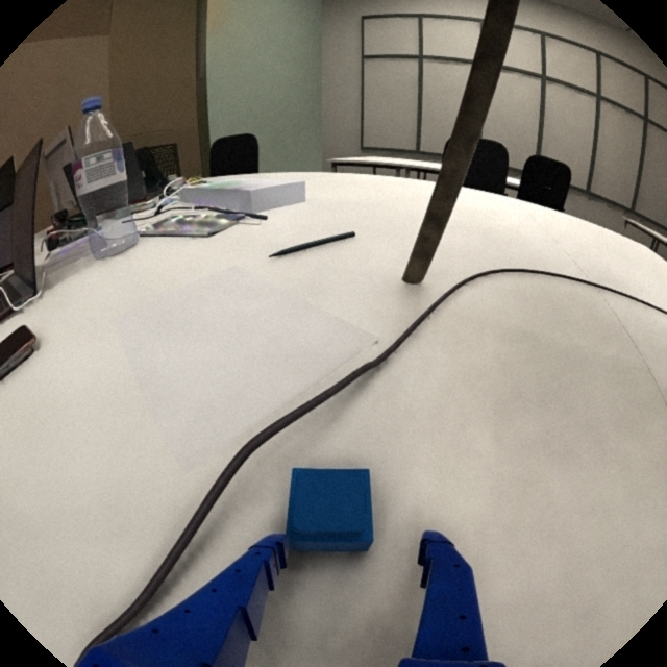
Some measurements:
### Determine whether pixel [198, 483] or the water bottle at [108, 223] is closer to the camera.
pixel [198, 483]

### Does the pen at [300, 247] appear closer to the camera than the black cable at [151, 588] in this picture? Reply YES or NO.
NO

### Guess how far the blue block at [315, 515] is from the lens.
approx. 9.1 centimetres

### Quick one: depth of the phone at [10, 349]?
approx. 17.4 centimetres

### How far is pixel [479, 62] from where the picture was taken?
approx. 12.3 centimetres

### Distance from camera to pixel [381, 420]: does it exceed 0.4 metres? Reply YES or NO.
NO

